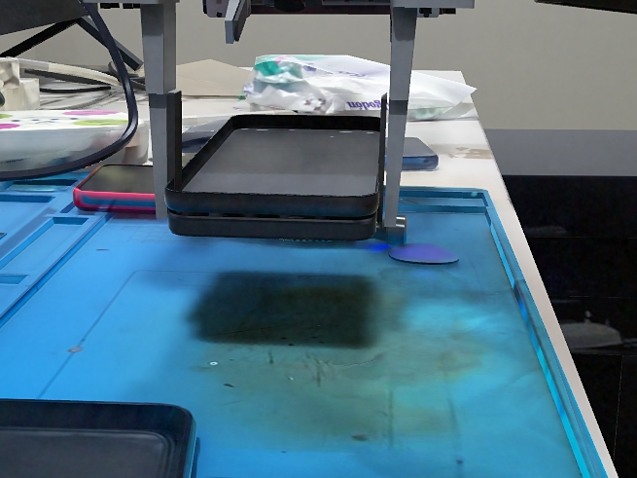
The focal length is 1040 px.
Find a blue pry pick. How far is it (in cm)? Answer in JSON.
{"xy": [425, 253], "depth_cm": 51.6}
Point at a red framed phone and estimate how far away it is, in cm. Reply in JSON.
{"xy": [98, 187], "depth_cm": 59.9}
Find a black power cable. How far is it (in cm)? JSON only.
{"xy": [100, 155], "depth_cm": 64.7}
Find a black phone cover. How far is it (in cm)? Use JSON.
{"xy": [271, 183], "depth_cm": 40.2}
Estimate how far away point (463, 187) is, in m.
0.650
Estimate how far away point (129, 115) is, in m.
0.679
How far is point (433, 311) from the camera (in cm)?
44.2
